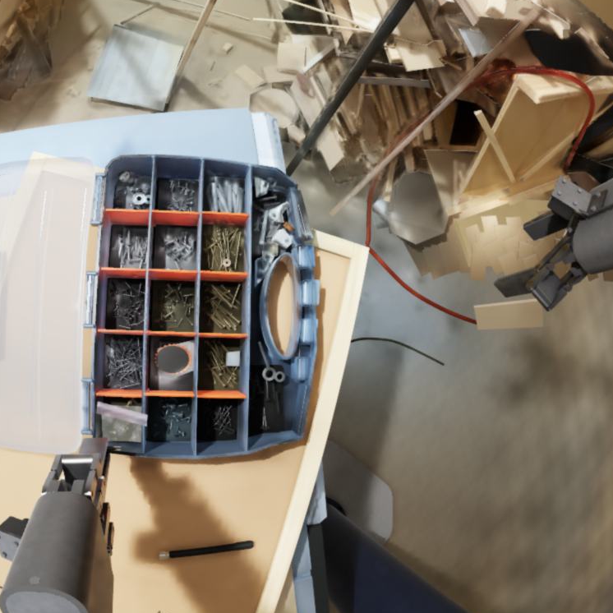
* **nearer the camera, pixel (389, 268) or the red hose @ (564, 76):** The red hose @ (564, 76).
* **pixel (366, 555) depth value:** 89.0 centimetres.
* **camera depth of pixel (195, 403):** 40.8 centimetres.
* **the red hose @ (564, 76) to pixel (111, 246) dist:** 88.4 centimetres.
* **front-most of pixel (209, 274), pixel (324, 387):** Pixel (209, 274).
